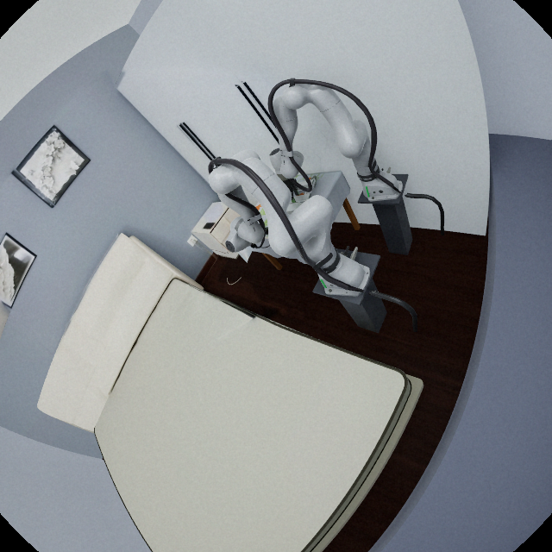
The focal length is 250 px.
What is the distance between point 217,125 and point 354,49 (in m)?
1.165

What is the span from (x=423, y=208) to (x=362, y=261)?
74.8 centimetres

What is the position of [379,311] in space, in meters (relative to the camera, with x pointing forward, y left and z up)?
(1.272, -0.564, -0.194)

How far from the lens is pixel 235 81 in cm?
116.7

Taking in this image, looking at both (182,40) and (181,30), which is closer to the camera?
(181,30)

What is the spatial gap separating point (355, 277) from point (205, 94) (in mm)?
1514

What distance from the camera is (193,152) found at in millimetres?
2042

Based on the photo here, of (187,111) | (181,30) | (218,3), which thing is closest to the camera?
(218,3)

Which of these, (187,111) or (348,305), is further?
(187,111)

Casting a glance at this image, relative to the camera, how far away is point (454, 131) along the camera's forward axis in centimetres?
82.2

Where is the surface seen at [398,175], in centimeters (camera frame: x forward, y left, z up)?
(118.5, -67.3, 55.0)

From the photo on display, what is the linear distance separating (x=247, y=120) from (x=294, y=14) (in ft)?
2.715

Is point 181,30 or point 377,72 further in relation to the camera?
point 181,30

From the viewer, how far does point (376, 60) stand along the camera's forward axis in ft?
2.419

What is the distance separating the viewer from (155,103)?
1.574m

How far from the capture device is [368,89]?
35.07 inches

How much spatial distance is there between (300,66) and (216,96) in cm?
66.1

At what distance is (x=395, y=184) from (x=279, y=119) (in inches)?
25.51

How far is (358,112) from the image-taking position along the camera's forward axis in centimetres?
104.1

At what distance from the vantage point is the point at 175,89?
1370 millimetres

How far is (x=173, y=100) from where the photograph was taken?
1.488 m

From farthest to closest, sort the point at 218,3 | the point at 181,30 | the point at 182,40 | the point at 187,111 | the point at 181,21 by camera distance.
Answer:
the point at 187,111, the point at 182,40, the point at 181,30, the point at 181,21, the point at 218,3

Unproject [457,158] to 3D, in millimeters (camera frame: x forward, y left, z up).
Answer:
(932, -913, 592)
